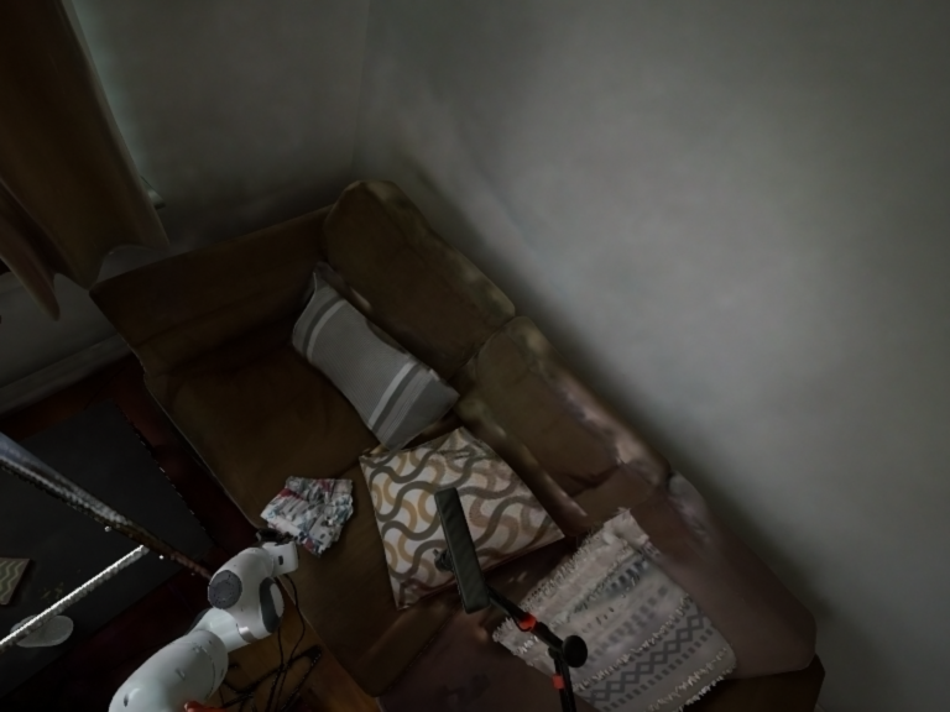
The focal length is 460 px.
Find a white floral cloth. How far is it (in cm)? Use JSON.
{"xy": [325, 511], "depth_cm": 137.9}
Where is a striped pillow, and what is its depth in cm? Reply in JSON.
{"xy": [364, 361], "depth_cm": 148.9}
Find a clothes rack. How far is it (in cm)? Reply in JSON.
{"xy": [48, 481], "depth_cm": 52.4}
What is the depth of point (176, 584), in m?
1.58
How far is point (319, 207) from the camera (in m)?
2.13
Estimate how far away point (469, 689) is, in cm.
131.5
